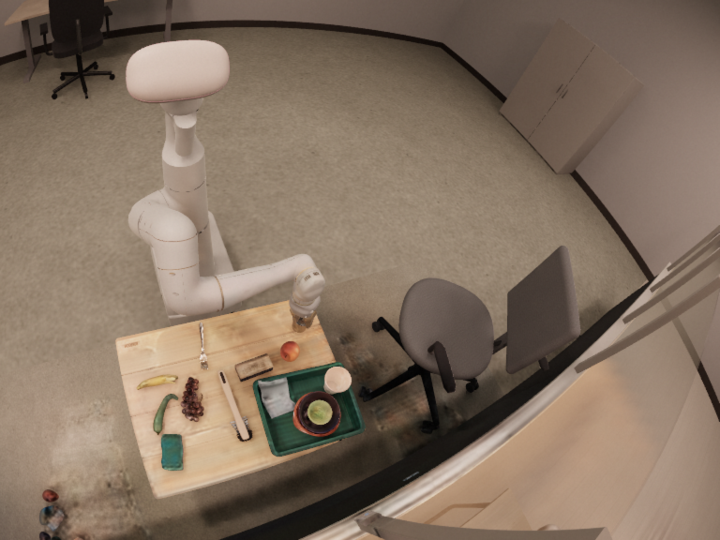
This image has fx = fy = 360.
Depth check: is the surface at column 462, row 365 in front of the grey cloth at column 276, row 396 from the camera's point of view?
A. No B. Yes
A. No
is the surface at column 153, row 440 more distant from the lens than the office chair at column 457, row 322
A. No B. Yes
A. No
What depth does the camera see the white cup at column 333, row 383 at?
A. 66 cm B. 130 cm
B. 130 cm
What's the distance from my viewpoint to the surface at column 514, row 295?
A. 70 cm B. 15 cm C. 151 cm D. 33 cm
C. 151 cm
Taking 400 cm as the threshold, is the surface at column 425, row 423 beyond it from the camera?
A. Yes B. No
B. No
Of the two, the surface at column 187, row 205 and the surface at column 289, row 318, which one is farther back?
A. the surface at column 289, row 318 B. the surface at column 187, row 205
A. the surface at column 289, row 318
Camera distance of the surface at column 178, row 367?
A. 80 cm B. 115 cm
B. 115 cm
